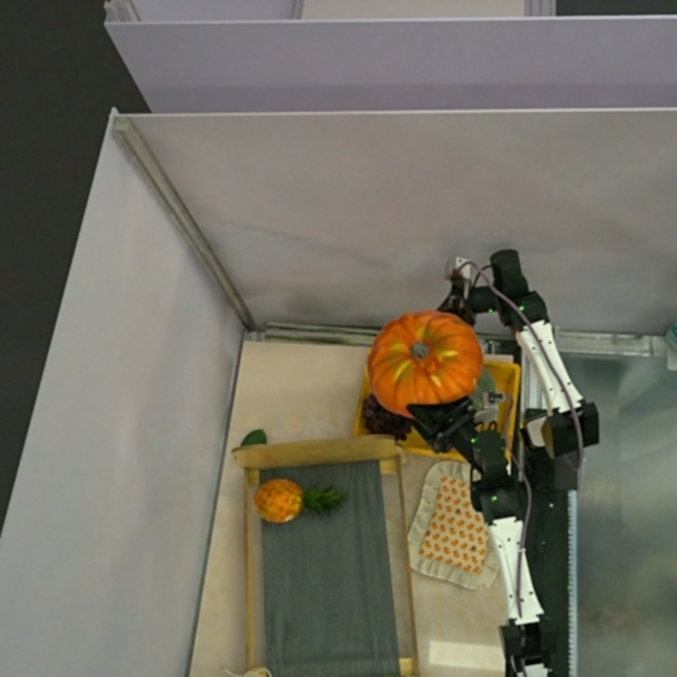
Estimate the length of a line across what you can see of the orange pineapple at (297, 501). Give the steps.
True span: about 19.8 cm
Opposite edges: (253, 498), (341, 505)
Span in pixels = sqrt((341 - 253)^2 + (505 - 498)^2) = 88 px
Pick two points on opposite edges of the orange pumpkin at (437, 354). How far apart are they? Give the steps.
True span: about 23.2 cm
Opposite edges: (369, 380), (477, 339)
Span in pixels = sqrt((477 - 369)^2 + (380 - 339)^2) = 116 px
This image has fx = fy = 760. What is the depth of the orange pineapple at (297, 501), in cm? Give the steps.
Distance = focal length * true span / span in pixels = 760 * 19.8 / 88 = 171.0 cm
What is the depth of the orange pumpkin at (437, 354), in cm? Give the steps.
Distance = focal length * true span / span in pixels = 760 * 23.2 / 116 = 152.0 cm
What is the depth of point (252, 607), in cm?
170.1
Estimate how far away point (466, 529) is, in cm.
172.1
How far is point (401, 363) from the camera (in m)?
1.511
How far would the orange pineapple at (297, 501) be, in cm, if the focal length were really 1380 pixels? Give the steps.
Distance = focal length * true span / span in pixels = 1380 * 19.8 / 88 = 310.5 cm
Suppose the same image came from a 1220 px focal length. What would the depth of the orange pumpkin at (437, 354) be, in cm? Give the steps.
Distance = focal length * true span / span in pixels = 1220 * 23.2 / 116 = 244.0 cm
